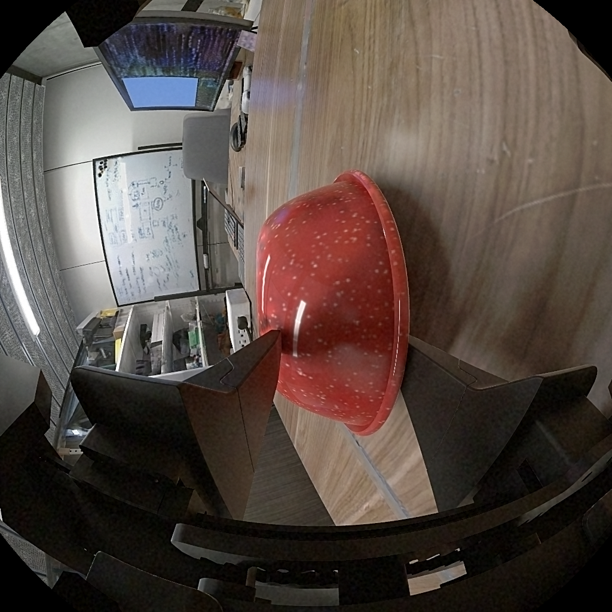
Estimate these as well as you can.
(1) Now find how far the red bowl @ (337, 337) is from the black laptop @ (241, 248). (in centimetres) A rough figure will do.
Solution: 83 cm
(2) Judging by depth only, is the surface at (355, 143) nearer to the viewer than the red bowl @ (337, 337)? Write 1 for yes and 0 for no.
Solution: 0
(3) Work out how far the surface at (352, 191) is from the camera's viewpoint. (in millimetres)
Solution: 112 mm
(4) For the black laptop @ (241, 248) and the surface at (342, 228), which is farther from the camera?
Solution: the black laptop @ (241, 248)
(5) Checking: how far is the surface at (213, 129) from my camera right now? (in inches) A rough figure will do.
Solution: 51 in
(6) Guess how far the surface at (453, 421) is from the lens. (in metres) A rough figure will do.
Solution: 0.06 m
